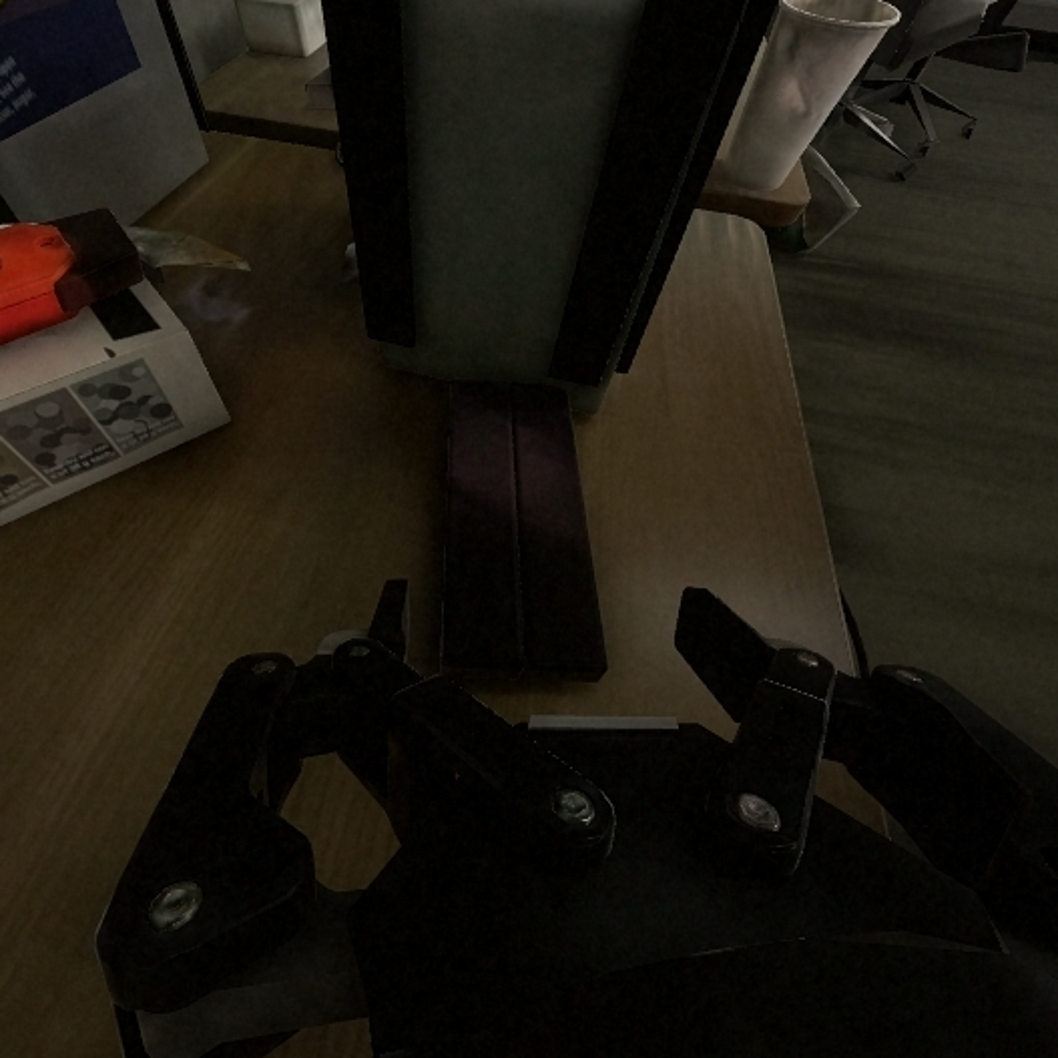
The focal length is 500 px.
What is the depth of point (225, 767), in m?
0.08
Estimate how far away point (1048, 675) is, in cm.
84.7
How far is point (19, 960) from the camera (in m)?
0.15
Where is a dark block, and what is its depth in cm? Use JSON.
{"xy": [518, 575], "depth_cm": 21.1}
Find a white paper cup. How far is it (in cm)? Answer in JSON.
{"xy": [789, 93], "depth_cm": 38.1}
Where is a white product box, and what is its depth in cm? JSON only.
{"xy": [131, 368], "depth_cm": 21.7}
